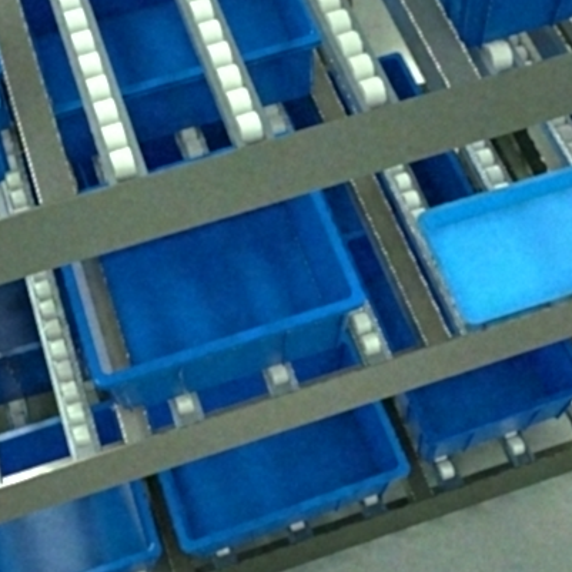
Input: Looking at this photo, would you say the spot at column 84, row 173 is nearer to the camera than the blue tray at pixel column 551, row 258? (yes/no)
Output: No.
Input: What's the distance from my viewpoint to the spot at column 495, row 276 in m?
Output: That's 1.6 m.
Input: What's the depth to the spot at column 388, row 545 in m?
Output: That's 2.1 m.
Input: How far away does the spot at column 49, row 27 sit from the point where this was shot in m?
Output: Estimated at 1.8 m.
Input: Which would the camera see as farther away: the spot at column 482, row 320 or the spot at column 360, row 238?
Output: That would be the spot at column 360, row 238.
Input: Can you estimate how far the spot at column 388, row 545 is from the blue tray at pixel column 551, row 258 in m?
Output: It comes to 0.7 m.
